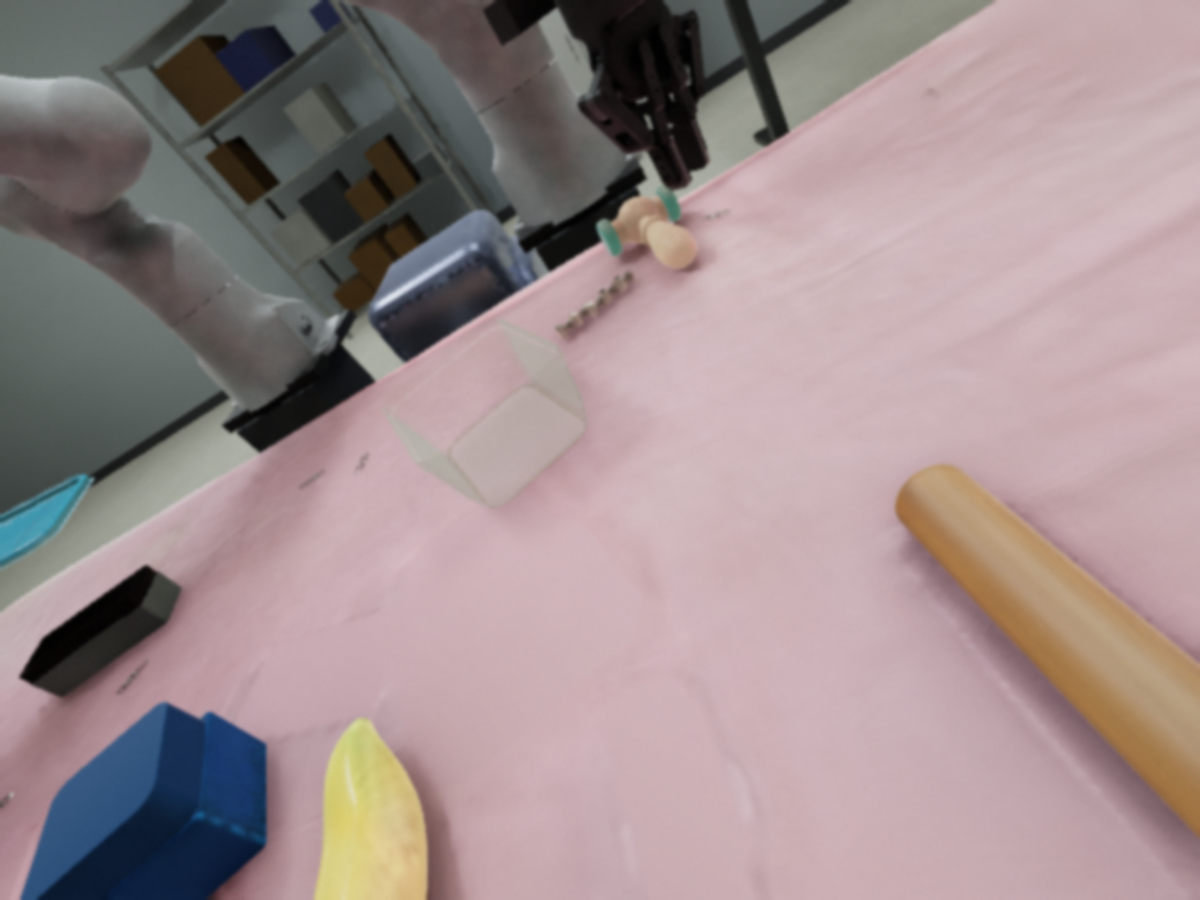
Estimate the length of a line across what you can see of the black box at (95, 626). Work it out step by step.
Physical size ≈ 5.2 cm
Opposite edges: (83, 609), (118, 657)
Size in pixels = √((118 - 83)² + (657 - 609)²) = 59 px
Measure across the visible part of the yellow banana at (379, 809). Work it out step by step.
Physical size ≈ 3.7 cm
Opposite edges: (324, 809), (421, 809)
Size in pixels = 421 - 324 = 97 px
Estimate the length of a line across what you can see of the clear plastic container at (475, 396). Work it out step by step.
Physical size ≈ 10.2 cm
Opposite edges: (422, 469), (564, 356)
Size in pixels = √((564 - 422)² + (469 - 356)²) = 181 px
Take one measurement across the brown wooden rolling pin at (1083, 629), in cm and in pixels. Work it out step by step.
Physical size ≈ 2.7 cm
Opposite edges: (1040, 671), (1117, 598)
Size in pixels = √((1117 - 1040)² + (671 - 598)²) = 106 px
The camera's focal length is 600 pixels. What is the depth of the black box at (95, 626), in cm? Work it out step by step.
Distance = focal length × physical size / size in pixels = 600 × 5.2 / 59 = 52.9 cm
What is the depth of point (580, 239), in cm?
73.0
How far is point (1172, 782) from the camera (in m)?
0.13
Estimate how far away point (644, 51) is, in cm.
42.4
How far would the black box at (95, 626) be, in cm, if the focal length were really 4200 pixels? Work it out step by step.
Distance = focal length × physical size / size in pixels = 4200 × 5.2 / 59 = 370.2 cm
